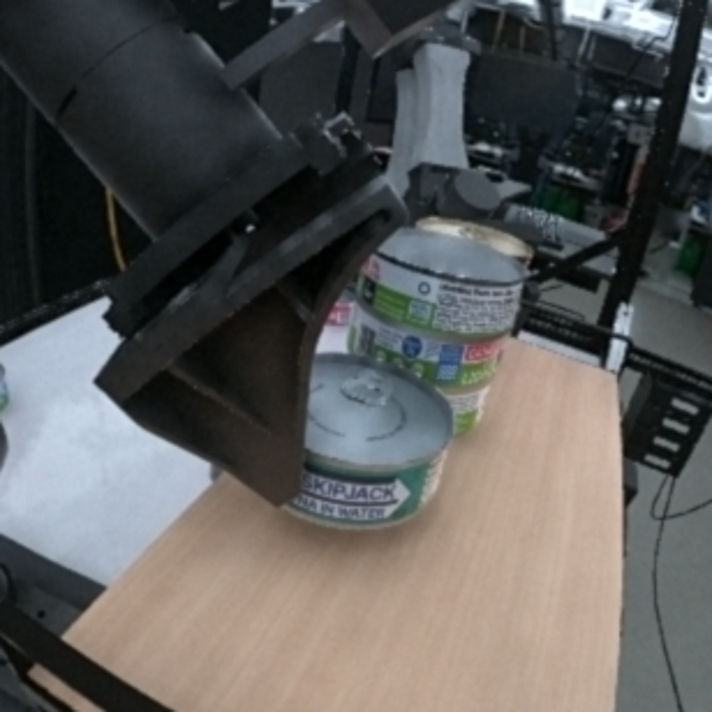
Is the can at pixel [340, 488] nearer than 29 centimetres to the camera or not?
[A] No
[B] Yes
[B]
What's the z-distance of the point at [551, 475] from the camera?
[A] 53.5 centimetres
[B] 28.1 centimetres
[B]
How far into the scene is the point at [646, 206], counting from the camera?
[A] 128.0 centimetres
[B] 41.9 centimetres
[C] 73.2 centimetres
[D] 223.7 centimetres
[C]
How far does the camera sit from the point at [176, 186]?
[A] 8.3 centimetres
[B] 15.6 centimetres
[B]
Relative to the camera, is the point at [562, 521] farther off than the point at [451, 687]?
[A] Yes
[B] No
[A]
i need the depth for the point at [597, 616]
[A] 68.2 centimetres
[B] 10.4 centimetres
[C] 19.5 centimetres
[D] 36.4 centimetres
[C]
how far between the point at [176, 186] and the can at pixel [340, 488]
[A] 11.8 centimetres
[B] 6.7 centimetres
[A]
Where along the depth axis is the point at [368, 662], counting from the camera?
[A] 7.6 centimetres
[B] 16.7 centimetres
[B]
